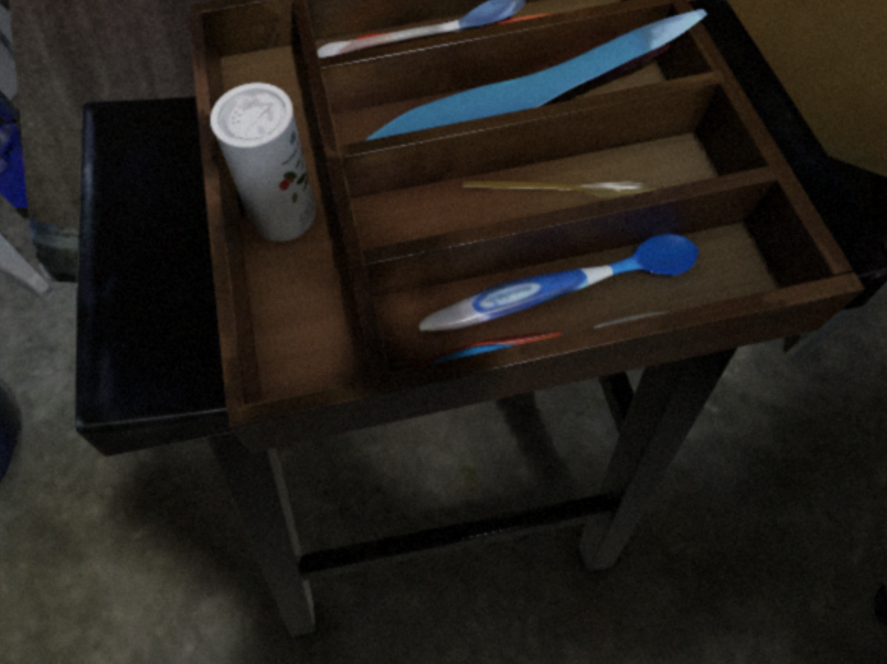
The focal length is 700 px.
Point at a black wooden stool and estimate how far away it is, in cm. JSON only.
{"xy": [140, 347], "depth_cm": 38.4}
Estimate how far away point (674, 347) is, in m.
0.352
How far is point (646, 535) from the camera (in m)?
0.969
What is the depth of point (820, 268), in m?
0.347
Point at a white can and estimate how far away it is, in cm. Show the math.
Position in the image: (276, 207)
Opposite edges: (239, 85), (300, 234)
Size in the image = sqrt((300 - 239)^2 + (234 - 85)^2) = 161 px
Real size: about 9.3 cm
Distance = focal length * real size / size in the image = 700 * 9.3 / 161 = 40.4 cm
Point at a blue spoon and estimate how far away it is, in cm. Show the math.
Position in the image: (660, 253)
Opposite edges: (430, 313), (696, 247)
Size in the image = sqrt((696 - 430)^2 + (313 - 247)^2) = 274 px
Real size: about 15.6 cm
Distance = focal length * real size / size in the image = 700 * 15.6 / 274 = 39.9 cm
